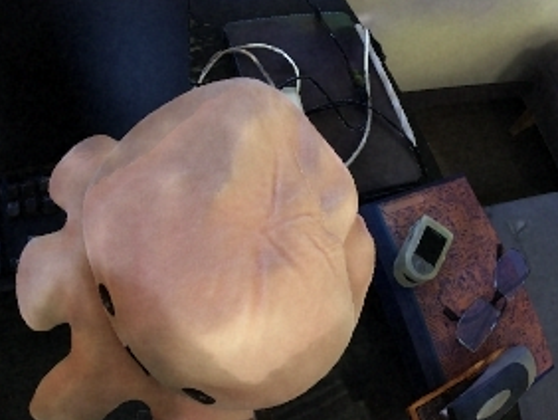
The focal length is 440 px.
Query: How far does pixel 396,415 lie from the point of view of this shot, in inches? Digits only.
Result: 15.9
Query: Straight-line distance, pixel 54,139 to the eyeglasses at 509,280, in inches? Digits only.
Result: 17.5
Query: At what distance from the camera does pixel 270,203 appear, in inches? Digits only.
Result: 4.7
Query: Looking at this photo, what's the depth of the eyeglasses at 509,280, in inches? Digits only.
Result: 16.1
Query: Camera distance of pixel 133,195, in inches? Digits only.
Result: 4.6
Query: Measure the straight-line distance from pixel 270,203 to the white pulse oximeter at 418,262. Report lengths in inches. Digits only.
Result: 11.2
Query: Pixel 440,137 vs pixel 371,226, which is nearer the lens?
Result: pixel 371,226
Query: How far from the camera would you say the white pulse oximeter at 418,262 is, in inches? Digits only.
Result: 14.7
